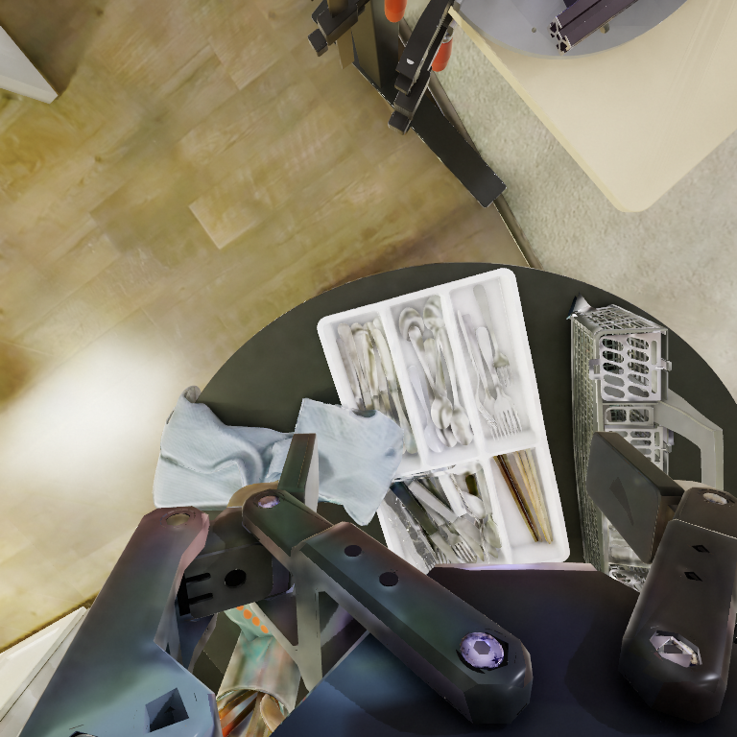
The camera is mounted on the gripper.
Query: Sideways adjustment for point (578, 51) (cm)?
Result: Right 15.1 centimetres.
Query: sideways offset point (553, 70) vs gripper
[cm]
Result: Right 13.6 centimetres.
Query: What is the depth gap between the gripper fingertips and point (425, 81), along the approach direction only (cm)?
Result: 37.4 centimetres.
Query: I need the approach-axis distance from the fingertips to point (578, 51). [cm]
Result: 30.8 centimetres.
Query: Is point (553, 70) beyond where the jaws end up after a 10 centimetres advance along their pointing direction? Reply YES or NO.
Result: YES.
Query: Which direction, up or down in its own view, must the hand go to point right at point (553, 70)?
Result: Up.
